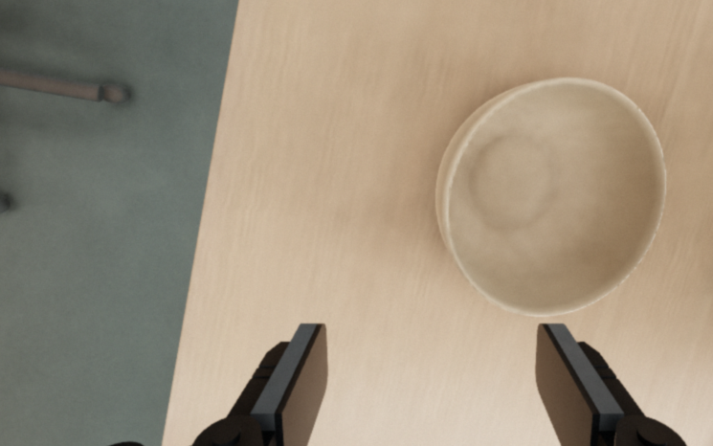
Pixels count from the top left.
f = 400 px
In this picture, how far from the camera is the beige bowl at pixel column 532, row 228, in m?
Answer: 0.198 metres
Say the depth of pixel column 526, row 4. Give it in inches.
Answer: 6.8 inches
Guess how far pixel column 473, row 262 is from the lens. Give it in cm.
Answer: 18.2 centimetres
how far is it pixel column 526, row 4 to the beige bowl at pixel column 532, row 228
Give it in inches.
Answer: 4.5 inches
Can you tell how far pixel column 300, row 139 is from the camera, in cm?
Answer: 18.9 centimetres
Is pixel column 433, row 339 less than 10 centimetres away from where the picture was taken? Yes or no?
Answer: no
